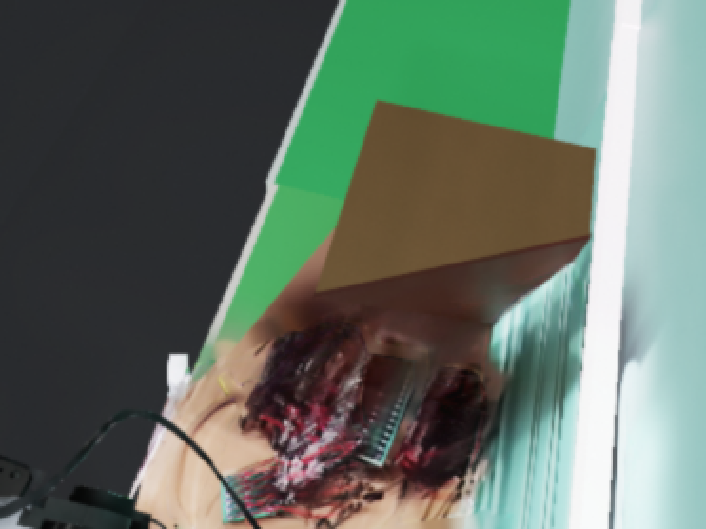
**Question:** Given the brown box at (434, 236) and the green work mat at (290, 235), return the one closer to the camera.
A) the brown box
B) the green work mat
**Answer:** A) the brown box

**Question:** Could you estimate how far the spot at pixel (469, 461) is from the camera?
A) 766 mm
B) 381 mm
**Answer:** A) 766 mm

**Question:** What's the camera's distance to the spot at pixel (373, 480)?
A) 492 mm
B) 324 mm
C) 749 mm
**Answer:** C) 749 mm

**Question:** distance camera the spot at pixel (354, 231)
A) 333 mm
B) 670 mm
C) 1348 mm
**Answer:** B) 670 mm

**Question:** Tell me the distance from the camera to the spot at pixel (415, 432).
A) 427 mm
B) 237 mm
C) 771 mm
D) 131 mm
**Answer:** C) 771 mm

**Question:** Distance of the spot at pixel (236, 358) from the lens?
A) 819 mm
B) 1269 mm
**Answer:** A) 819 mm

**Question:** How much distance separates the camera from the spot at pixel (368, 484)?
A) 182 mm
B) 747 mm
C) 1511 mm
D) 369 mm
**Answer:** B) 747 mm

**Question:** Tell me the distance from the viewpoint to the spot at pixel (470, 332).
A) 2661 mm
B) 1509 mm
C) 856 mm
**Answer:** C) 856 mm

